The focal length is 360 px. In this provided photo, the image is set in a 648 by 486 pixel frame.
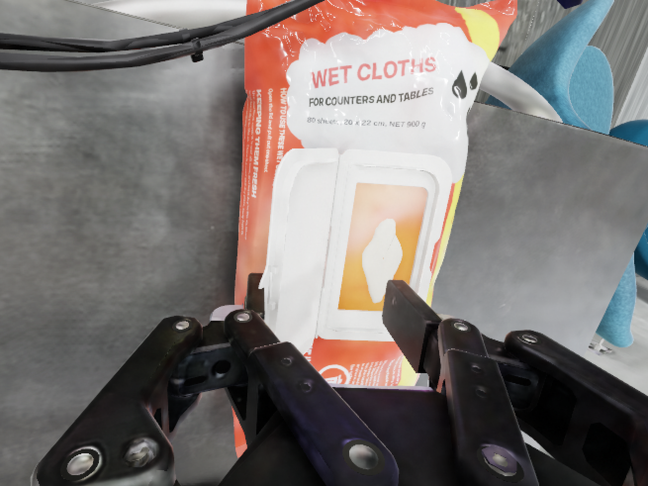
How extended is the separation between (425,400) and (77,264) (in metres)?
0.174

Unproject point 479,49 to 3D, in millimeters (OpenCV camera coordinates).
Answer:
(76, -99, 199)

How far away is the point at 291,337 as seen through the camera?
0.180 m

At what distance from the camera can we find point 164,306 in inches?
8.23

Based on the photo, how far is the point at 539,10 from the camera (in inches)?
62.69

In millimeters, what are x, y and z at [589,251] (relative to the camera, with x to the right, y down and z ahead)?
(301, 9, 494)

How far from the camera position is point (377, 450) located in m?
0.069

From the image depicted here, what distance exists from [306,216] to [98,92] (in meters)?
0.114

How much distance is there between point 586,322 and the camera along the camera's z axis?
57.0 centimetres

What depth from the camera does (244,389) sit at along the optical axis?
11.5 centimetres

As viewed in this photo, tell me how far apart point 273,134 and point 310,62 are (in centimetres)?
3.5

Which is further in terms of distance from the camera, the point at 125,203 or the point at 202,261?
the point at 202,261

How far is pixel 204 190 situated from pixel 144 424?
14.9 centimetres

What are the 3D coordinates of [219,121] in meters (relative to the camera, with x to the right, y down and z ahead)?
(-0.059, -0.067, 0.188)

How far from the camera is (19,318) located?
0.539 ft

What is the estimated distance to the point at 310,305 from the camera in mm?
195

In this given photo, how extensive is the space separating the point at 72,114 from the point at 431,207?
188 millimetres

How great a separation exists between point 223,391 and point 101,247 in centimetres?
14.2

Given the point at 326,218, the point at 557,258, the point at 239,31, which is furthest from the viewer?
the point at 557,258

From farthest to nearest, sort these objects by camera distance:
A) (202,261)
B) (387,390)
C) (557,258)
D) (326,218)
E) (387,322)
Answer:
(557,258) → (202,261) → (326,218) → (387,322) → (387,390)

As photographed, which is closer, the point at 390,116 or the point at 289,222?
the point at 289,222

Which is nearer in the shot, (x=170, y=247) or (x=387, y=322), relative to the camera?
(x=387, y=322)

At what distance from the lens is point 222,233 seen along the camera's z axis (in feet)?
0.700
